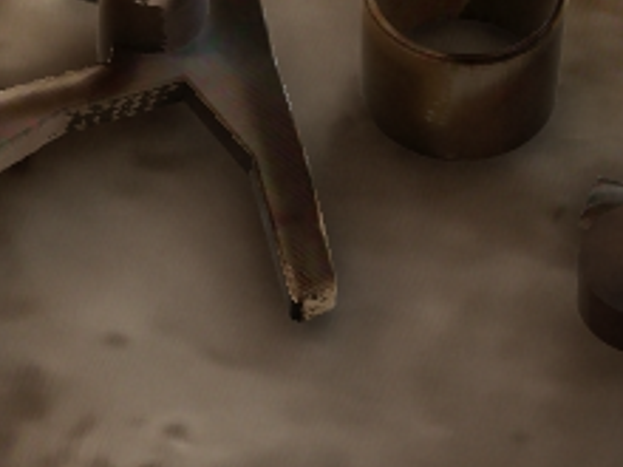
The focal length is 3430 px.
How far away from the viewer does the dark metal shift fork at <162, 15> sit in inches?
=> 38.9
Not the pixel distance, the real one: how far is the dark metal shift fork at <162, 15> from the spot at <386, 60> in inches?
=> 2.6
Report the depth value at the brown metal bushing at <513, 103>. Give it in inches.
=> 39.0
